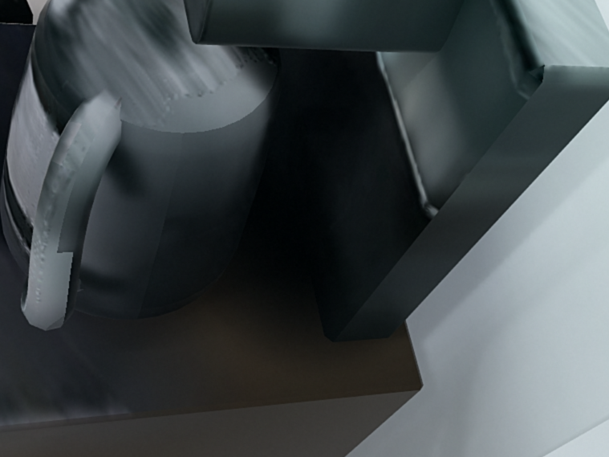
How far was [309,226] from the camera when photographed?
607mm

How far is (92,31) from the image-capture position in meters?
0.432

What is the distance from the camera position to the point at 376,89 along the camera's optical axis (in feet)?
1.649

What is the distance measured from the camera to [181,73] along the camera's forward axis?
0.433m

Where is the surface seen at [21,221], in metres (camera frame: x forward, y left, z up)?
(0.512, 0.160, 0.004)

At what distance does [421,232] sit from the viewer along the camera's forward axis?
18.47 inches

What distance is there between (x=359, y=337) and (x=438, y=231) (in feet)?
0.459

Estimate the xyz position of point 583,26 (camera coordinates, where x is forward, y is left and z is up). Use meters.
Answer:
(0.386, -0.118, 0.086)

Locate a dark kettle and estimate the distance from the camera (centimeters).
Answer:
[125, 88], 42.3 centimeters

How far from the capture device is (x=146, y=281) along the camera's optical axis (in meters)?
0.515

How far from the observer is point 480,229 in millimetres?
480

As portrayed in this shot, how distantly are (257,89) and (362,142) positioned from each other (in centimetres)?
9.5

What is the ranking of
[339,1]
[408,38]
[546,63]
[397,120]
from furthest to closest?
[397,120] > [408,38] > [339,1] > [546,63]

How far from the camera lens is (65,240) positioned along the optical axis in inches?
16.49

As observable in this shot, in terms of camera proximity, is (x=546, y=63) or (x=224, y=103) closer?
(x=546, y=63)

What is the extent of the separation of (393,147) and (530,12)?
4.88 inches

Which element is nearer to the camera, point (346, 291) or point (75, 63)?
point (75, 63)
